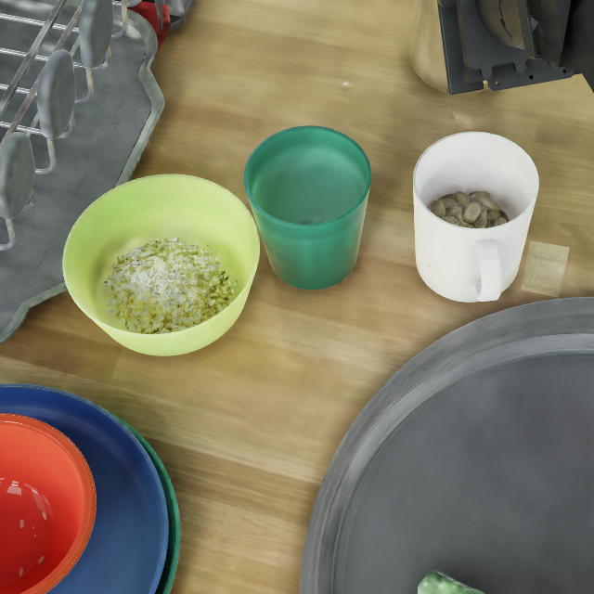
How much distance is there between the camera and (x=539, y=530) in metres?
0.675

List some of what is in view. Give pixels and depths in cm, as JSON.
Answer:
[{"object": "green cup", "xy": [318, 204], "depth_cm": 78.7}, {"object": "grey dish rack", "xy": [16, 190], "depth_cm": 69.5}, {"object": "yellow-green bowl", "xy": [179, 212], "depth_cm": 78.5}, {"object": "rice", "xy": [142, 306], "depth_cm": 76.4}, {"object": "white mug", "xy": [503, 162], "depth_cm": 73.7}]

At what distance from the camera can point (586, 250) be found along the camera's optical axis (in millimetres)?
777

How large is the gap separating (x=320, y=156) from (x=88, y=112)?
18.2cm

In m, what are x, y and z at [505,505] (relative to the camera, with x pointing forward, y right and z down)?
(0.684, 0.117, 0.117)

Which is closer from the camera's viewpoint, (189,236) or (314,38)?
(189,236)

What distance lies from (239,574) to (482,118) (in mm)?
360

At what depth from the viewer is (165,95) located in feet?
2.852

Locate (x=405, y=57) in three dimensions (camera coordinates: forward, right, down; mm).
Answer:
(876, 78, -172)

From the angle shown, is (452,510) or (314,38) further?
(314,38)

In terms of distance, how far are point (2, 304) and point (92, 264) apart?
0.061 m

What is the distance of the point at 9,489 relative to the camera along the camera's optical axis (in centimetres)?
68.0

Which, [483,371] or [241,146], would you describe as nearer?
[483,371]

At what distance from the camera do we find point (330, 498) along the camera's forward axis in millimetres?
682

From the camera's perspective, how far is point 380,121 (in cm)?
84.5

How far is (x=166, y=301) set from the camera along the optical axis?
764 mm

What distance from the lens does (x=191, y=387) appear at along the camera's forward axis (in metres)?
0.739

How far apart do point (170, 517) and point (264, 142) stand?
0.747 feet
